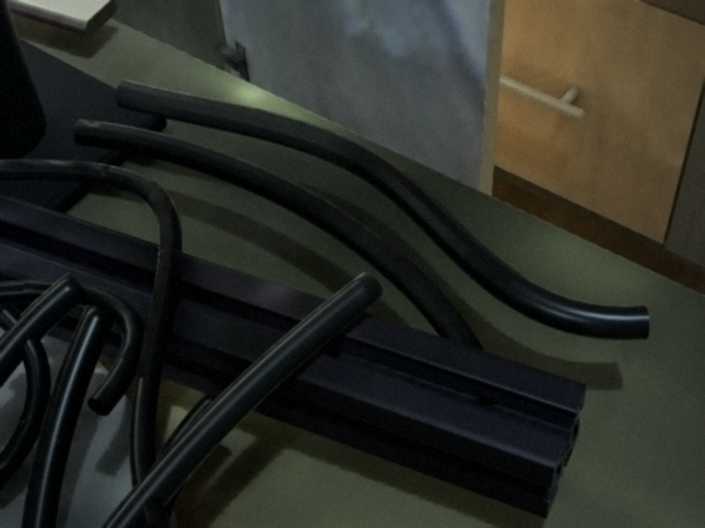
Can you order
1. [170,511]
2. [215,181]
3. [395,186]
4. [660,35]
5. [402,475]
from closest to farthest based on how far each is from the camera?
[170,511], [402,475], [395,186], [215,181], [660,35]

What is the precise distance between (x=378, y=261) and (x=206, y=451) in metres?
0.078

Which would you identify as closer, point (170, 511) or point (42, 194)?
point (170, 511)

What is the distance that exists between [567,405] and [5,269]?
0.150 metres

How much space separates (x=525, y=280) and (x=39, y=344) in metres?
0.124

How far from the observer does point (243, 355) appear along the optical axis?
0.283m

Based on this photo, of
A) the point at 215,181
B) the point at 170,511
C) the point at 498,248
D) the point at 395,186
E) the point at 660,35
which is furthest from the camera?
the point at 660,35

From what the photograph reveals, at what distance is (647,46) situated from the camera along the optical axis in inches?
43.02

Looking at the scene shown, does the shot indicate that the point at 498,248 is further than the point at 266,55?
No

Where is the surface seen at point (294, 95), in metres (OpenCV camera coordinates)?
(-0.065, -0.187, 1.277)

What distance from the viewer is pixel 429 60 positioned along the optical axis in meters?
1.037

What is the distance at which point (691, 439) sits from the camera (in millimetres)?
301

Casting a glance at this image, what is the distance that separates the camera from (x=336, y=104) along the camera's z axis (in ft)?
3.985

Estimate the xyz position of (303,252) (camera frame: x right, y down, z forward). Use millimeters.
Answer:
(-15, -4, 350)

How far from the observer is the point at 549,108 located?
123.0 centimetres

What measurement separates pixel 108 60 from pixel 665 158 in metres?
0.863

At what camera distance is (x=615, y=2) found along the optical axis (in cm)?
108.2

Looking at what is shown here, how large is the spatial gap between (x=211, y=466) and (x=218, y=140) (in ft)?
0.407

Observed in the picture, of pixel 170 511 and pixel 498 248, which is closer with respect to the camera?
pixel 170 511

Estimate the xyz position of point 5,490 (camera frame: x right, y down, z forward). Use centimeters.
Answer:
(-8.8, 5.8, 29.1)

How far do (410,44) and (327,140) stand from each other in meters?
0.731

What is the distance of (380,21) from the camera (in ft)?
3.484

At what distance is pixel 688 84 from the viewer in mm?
1093
